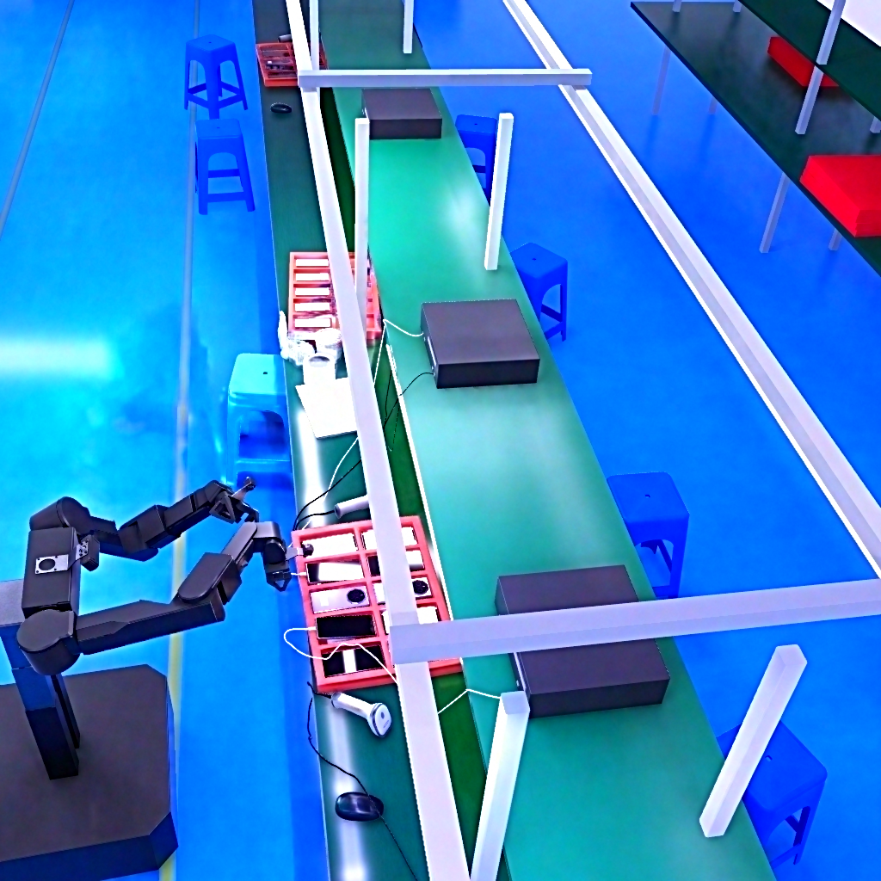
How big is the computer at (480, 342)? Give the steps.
Real size ≈ 31.8 cm
Edge pixels: (425, 346), (532, 339)
Size in pixels = √((532 - 425)² + (346 - 339)²) = 107 px
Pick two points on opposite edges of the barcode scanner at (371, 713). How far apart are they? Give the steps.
Real size ≈ 16.4 cm
Edge pixels: (338, 691), (391, 726)
Size in pixels = √((391 - 338)² + (726 - 691)²) = 64 px
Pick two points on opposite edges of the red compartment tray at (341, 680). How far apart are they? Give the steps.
Real size ≈ 20.5 cm
Edge pixels: (304, 613), (376, 601)
Size in pixels = √((376 - 304)² + (613 - 601)²) = 73 px
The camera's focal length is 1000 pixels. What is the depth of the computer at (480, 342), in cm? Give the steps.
Depth = focal length × real size / size in pixels = 1000 × 31.8 / 107 = 297.2 cm
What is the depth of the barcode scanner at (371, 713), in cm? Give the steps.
Depth = focal length × real size / size in pixels = 1000 × 16.4 / 64 = 256.2 cm
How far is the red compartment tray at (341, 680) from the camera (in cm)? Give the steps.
Depth = focal length × real size / size in pixels = 1000 × 20.5 / 73 = 280.8 cm
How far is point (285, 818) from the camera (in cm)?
318.5
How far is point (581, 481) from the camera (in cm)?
265.5
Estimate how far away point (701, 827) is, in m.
1.931
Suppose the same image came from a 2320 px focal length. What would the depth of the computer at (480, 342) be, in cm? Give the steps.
Depth = focal length × real size / size in pixels = 2320 × 31.8 / 107 = 689.5 cm
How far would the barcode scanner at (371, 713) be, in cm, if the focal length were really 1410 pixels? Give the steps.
Depth = focal length × real size / size in pixels = 1410 × 16.4 / 64 = 361.3 cm
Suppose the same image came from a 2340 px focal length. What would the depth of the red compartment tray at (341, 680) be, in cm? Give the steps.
Depth = focal length × real size / size in pixels = 2340 × 20.5 / 73 = 657.1 cm
